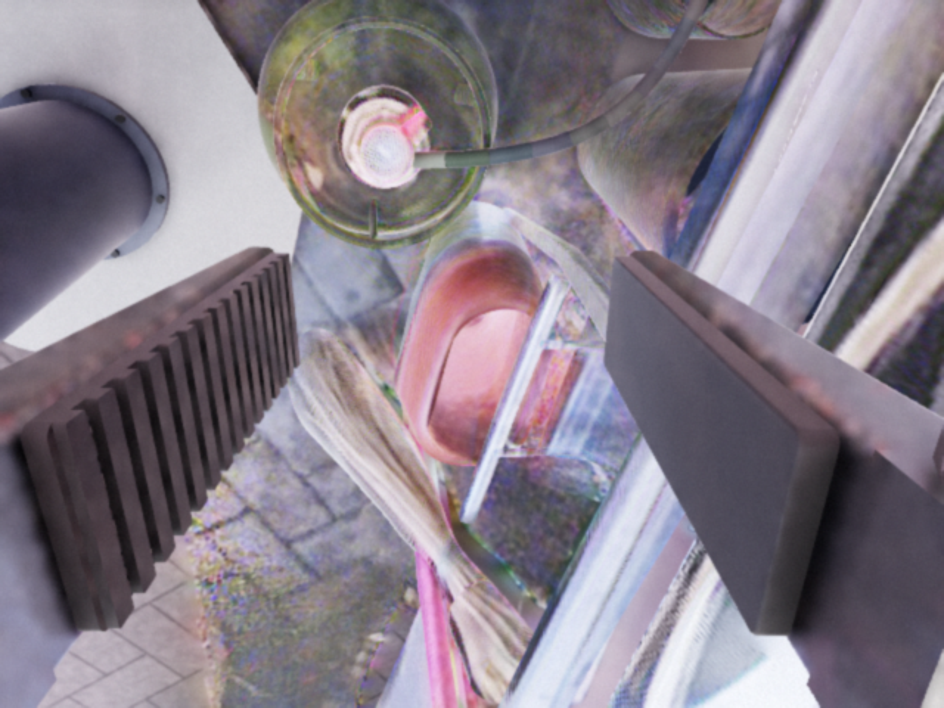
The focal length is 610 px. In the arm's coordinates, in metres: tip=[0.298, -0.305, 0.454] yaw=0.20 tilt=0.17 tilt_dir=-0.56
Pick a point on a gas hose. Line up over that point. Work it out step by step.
Gas hose: at (540, 149)
Spot straight below the gripper: (396, 81)
Offset right in the picture: about 0.118 m
Offset up in the picture: about -0.045 m
Picture right, in the arm's axes = (cos(yaw), sin(yaw)) = (cos(0.20), sin(0.20)) = (0.980, 0.199)
Picture up, in the arm's axes = (-sin(yaw), cos(yaw)) = (-0.199, 0.980)
Move = offset right * picture right + offset up * picture up = 0.118 * (0.980, 0.199) + (-0.045) * (-0.199, 0.980) = (0.125, -0.021) m
Target = tip + move = (0.298, -0.305) + (0.125, -0.021) = (0.423, -0.326) m
Distance to move = sqrt(0.125^2 + (-0.021)^2) = 0.127 m
Lined up already (within 0.02 m)? 0.127 >= 0.02, so no
